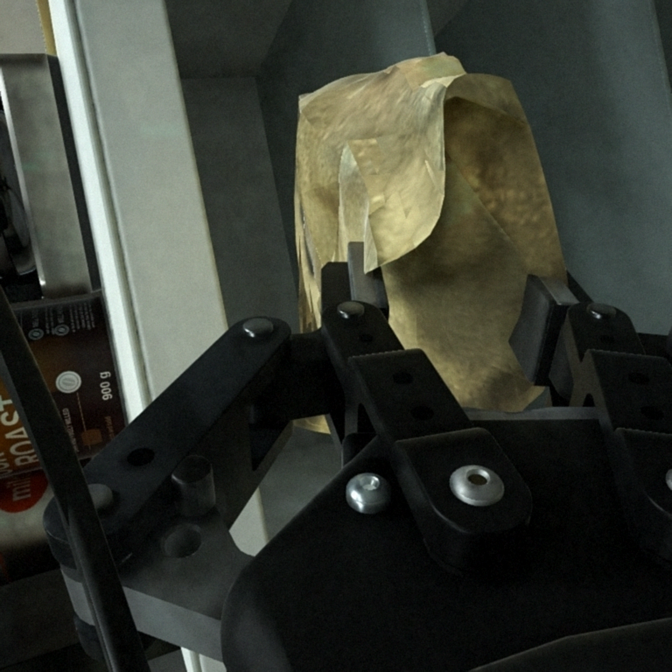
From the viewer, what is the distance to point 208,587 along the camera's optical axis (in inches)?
3.06

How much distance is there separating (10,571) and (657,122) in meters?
0.62

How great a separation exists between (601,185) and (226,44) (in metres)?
0.37

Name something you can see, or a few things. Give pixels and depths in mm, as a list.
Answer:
- coffeemaker (38, 136): 484 mm

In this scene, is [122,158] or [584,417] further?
[122,158]

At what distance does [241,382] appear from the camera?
0.337ft

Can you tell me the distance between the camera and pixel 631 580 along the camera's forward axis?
7.1 centimetres

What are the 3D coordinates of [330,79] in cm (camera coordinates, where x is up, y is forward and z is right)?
(20.5, 49.2, -0.5)

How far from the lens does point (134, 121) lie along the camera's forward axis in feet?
0.82

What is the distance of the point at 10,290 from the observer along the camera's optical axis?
53.8 cm

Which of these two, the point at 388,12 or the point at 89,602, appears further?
the point at 388,12

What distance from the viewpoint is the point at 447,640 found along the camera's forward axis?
65 mm

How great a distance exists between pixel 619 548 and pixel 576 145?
0.49m

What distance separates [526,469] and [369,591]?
3.1 cm

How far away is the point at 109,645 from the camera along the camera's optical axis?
0.07m

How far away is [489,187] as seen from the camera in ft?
0.47

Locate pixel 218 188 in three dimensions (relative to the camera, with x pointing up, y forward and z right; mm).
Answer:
(156, 654, -125)
